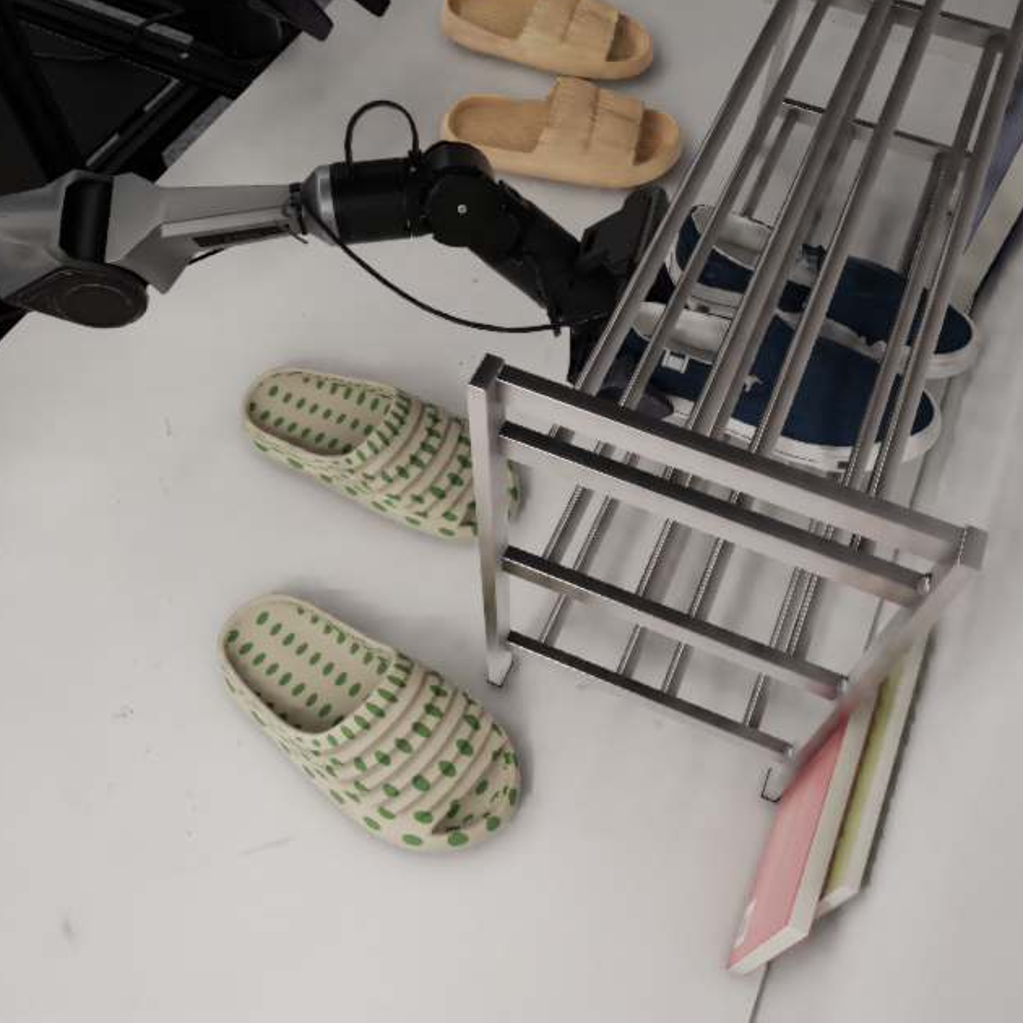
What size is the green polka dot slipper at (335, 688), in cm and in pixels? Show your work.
Physical size ~ 25.4 cm
Edges: (242, 605), (496, 831)
Apparent size = sqrt((496 - 242)**2 + (831 - 605)**2) = 340 px
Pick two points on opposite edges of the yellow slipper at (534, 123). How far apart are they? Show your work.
Physical size ~ 25.0 cm
Edges: (448, 109), (681, 148)
Apparent size = sqrt((681 - 448)**2 + (148 - 109)**2) = 236 px
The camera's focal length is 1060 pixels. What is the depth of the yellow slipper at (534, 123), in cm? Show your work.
Distance = focal length * physical size / apparent size = 1060 * 25.0 / 236 = 112.3 cm
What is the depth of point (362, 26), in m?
1.24
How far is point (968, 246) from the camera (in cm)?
93.4
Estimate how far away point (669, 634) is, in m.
0.62
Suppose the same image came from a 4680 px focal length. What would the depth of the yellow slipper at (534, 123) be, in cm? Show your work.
Distance = focal length * physical size / apparent size = 4680 * 25.0 / 236 = 495.8 cm
